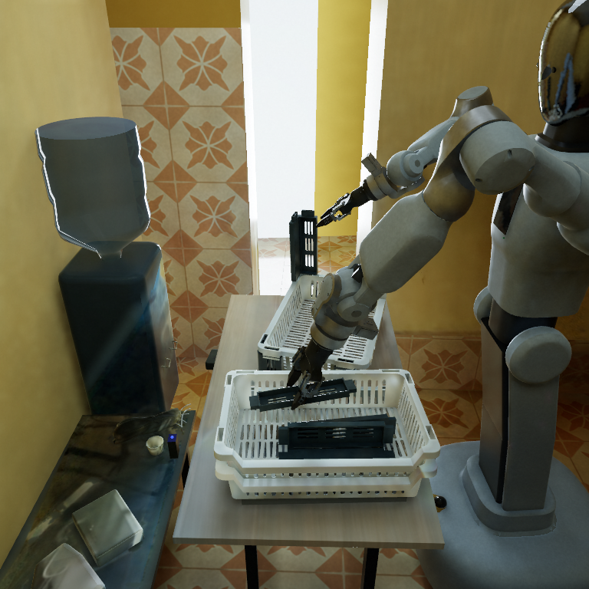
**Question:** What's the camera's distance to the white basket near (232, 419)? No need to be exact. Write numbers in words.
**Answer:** One hundred fifteen centimetres

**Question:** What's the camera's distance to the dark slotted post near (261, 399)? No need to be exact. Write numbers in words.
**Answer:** One hundred nineteen centimetres

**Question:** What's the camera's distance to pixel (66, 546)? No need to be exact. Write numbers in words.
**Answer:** One hundred thirty-four centimetres

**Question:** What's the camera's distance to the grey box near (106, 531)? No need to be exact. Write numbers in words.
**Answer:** One hundred thirty-eight centimetres

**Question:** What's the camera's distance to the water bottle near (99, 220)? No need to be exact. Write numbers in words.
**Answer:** One hundred forty-eight centimetres

